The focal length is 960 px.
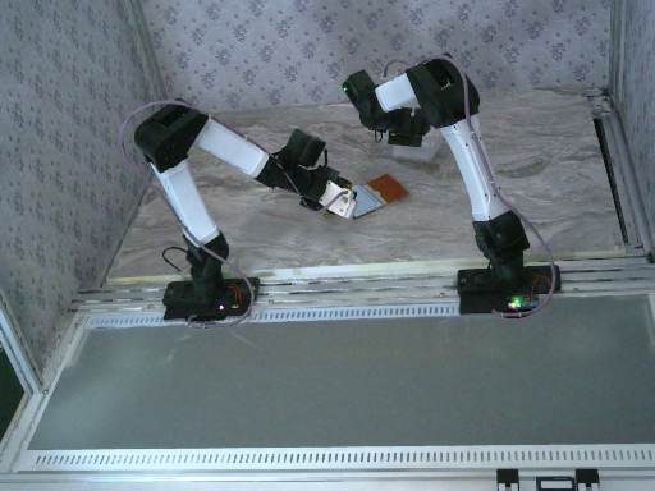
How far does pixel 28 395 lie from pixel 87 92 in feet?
2.380

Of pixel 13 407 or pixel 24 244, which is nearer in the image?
pixel 24 244

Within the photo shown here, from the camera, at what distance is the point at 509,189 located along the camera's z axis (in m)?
2.142

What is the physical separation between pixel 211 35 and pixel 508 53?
768mm

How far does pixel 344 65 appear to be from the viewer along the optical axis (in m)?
2.509

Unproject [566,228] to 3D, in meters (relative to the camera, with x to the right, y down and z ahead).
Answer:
(0.500, -0.036, 2.003)

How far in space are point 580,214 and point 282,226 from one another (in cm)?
65.2

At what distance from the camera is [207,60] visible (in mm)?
2542

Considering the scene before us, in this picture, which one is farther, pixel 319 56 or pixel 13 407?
pixel 13 407

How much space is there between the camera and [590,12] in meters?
2.349

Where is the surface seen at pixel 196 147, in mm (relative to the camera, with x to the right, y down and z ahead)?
(-342, -255, 2497)

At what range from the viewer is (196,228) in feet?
6.119

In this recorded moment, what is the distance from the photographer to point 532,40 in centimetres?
240.9

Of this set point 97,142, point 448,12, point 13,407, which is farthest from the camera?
point 13,407

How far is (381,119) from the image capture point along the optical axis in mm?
2049

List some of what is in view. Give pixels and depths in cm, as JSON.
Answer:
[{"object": "brown card holder", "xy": [378, 188], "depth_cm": 221.1}]

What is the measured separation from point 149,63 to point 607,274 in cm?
132.0

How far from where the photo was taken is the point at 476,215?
1.822 meters
